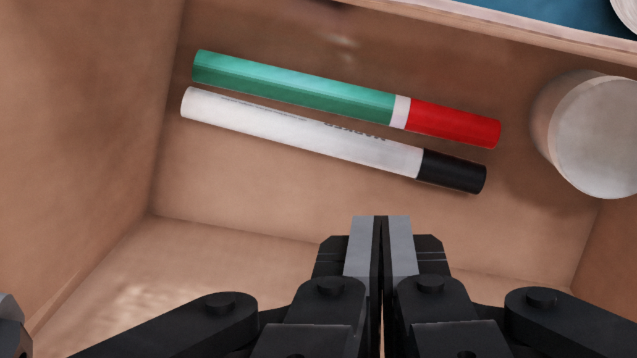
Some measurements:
1. I want to know the distance between the gripper fingertips and the green marker at column 361, row 100. (in mm) Tell me briefly.
The green marker at column 361, row 100 is 153 millimeters away.
2. In the tool frame, what's the up-or-down component of the offset to the point at column 501, row 58 from the tool axis? (in mm) Tell me briefly.
Go 30 millimeters up.
3. How big is the sideways gap from the hand to the white marker at column 317, row 133, and which way? (in mm) Tell me briefly.
Maybe 29 millimeters left.
4. Am I supposed to move up or down in my camera frame to point at the point at column 181, row 273? Tell me briefly.
In the picture, down.
